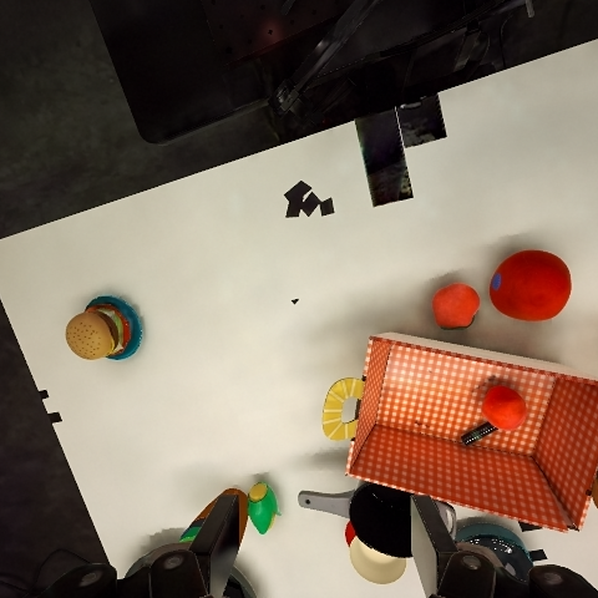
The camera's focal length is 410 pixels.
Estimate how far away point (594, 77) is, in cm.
44.0
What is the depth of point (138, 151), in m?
1.356
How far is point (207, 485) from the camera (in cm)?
65.1
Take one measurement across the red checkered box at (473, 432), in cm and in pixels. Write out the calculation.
Actual size ≈ 18.1 cm
Edges: (455, 504), (494, 351)
Apparent size = √((494 − 455)² + (504 − 351)²) = 158 px
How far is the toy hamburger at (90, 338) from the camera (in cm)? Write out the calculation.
Actual size ≈ 6.5 cm
Edges: (71, 319), (106, 353)
Apparent size = √((106 − 71)² + (353 − 319)²) = 49 px
Distance = focal length × actual size / apparent size = 410 × 6.5 / 49 = 54.4 cm
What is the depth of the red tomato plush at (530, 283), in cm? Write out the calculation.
Actual size ≈ 7.8 cm
Edges: (530, 250), (530, 321)
Apparent size = 321 − 250 = 71 px
Distance = focal length × actual size / apparent size = 410 × 7.8 / 71 = 45.0 cm
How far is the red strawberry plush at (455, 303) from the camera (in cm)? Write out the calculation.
Actual size ≈ 5.6 cm
Edges: (455, 283), (455, 330)
Apparent size = 330 − 283 = 47 px
Distance = focal length × actual size / apparent size = 410 × 5.6 / 47 = 48.9 cm
